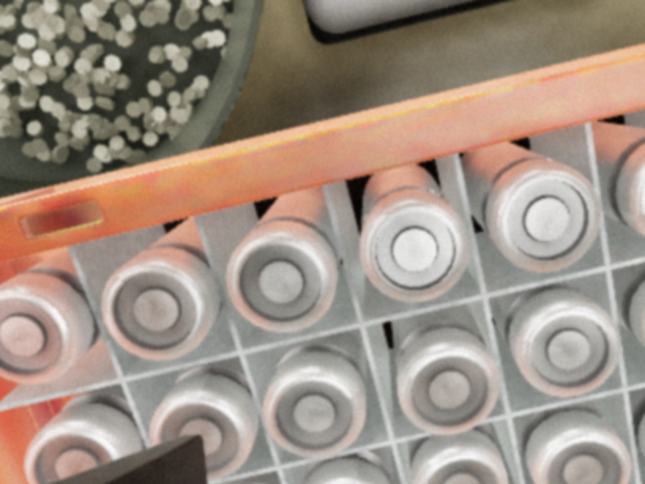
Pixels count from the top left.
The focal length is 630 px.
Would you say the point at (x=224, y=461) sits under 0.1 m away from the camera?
no
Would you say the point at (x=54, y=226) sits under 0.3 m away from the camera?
yes
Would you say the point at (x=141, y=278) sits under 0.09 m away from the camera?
no
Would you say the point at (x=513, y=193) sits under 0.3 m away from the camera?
yes
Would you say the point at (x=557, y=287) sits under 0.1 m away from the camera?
no
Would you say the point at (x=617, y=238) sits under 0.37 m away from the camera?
yes
